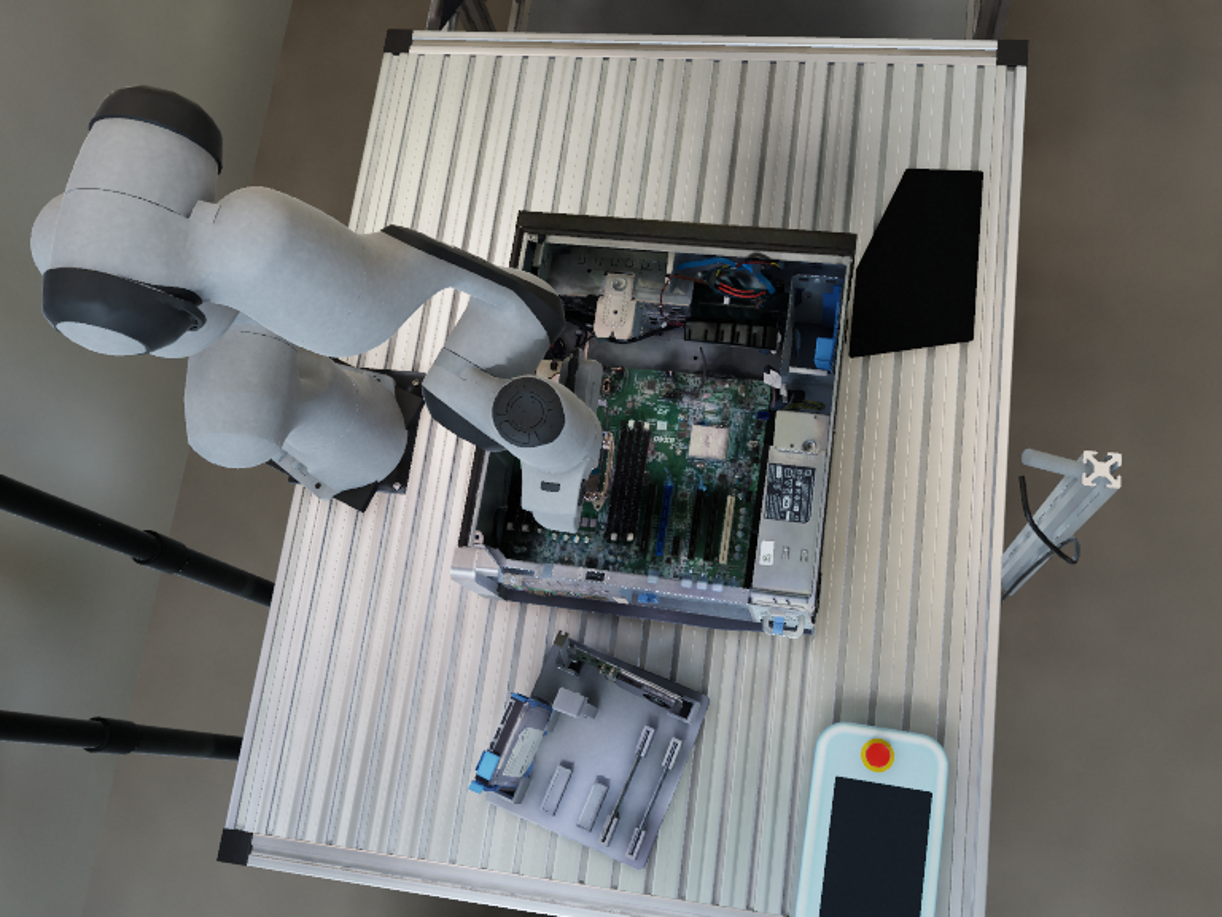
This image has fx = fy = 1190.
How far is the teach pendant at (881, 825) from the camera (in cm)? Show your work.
True size: about 15.0 cm
Edges: (806, 818), (943, 831)
Apparent size = sqrt((943 - 806)^2 + (831 - 818)^2) = 138 px
Distance = focal length * true size / apparent size = 1190 * 15.0 / 138 = 129.3 cm
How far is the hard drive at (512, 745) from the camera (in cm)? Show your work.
True size: about 10.8 cm
Edges: (493, 791), (533, 700)
Apparent size = sqrt((533 - 493)^2 + (791 - 700)^2) = 99 px
Distance = focal length * true size / apparent size = 1190 * 10.8 / 99 = 129.8 cm
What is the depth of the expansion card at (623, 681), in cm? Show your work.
True size: about 17.6 cm
Edges: (553, 642), (679, 713)
Apparent size = sqrt((679 - 553)^2 + (713 - 642)^2) = 145 px
Distance = focal length * true size / apparent size = 1190 * 17.6 / 145 = 144.4 cm
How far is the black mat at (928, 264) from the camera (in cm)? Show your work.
True size: about 14.9 cm
Edges: (861, 260), (978, 268)
Apparent size = sqrt((978 - 861)^2 + (268 - 260)^2) = 117 px
Distance = focal length * true size / apparent size = 1190 * 14.9 / 117 = 151.5 cm
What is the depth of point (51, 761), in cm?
204.6
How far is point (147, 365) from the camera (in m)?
2.224
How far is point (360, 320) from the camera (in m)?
1.010
